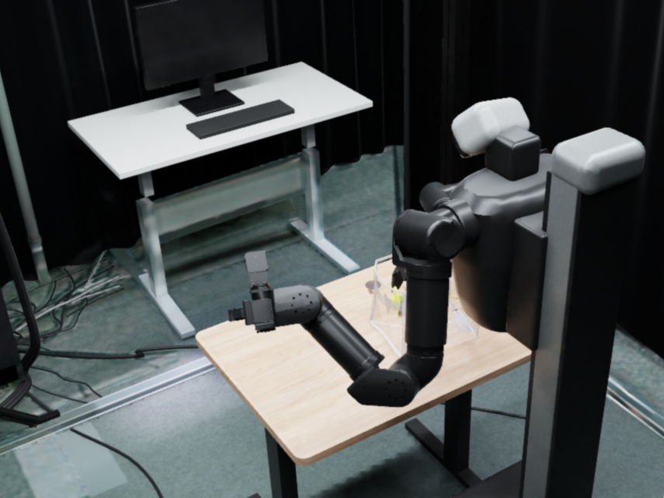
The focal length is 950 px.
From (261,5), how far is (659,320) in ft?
6.494

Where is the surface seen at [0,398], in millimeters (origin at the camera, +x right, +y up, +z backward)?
(-1225, -554, -3514)

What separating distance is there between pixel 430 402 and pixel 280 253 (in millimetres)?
2023

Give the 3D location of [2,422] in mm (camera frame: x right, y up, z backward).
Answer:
(-1178, -620, -3403)

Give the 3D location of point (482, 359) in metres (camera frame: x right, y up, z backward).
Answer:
(0.398, -0.294, -2.497)

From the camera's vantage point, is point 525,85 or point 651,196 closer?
point 651,196

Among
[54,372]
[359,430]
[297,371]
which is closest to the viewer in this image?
[359,430]

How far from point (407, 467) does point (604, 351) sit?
51.83 inches

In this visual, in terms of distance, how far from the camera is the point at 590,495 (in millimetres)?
2177

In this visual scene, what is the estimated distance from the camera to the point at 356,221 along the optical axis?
14.820ft

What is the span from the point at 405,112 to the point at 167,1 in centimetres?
107.2

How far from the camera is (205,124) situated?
12.169 feet

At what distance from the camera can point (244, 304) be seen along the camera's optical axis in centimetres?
206.4

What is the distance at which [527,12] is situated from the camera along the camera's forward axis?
11.760 feet

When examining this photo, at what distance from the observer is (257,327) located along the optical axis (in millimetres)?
1956

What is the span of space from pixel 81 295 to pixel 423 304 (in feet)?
8.298

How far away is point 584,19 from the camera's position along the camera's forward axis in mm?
3335

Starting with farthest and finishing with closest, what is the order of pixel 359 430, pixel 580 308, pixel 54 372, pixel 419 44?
pixel 419 44
pixel 54 372
pixel 359 430
pixel 580 308

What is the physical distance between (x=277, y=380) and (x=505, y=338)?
0.633 metres

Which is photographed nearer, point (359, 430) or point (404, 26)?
point (359, 430)

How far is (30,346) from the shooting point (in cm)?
348.2

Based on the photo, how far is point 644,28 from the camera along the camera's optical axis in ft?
10.204

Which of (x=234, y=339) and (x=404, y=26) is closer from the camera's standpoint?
(x=234, y=339)
